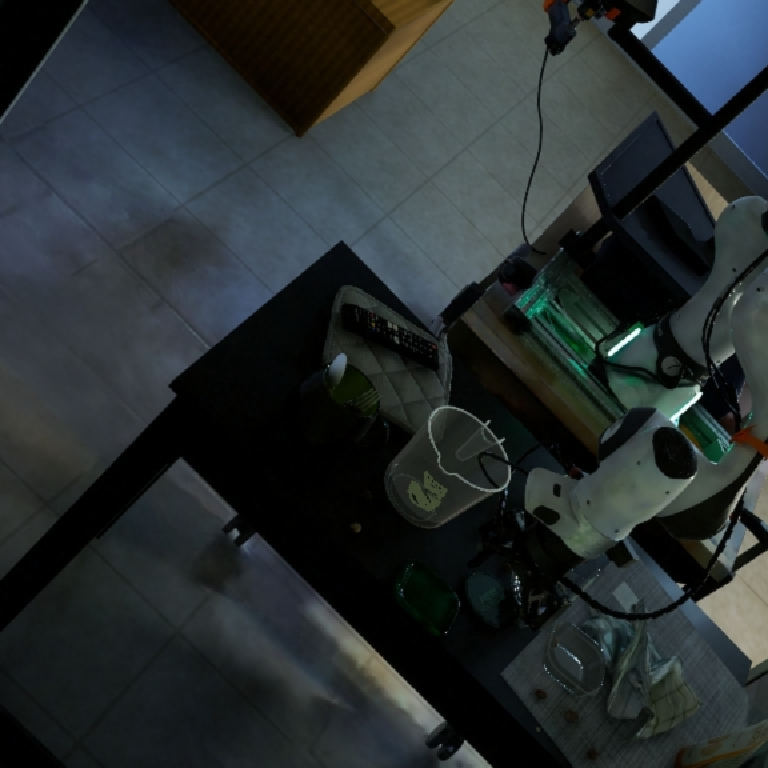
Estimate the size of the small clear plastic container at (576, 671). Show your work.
Actual size ≈ 9.3 cm
Opposite edges: (546, 638), (602, 683)
Size in the image = sqrt((602 - 546)^2 + (683 - 638)^2) = 72 px
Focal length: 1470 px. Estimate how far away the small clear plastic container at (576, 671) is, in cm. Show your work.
Distance from the camera = focal length * actual size / size in the image = 1470 * 9.3 / 72 = 189.9 cm
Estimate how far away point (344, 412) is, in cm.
177.1
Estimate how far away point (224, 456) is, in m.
1.812
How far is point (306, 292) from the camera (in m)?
2.053
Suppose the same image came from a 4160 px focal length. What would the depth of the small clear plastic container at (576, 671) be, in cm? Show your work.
Distance from the camera = focal length * actual size / size in the image = 4160 * 9.3 / 72 = 537.3 cm
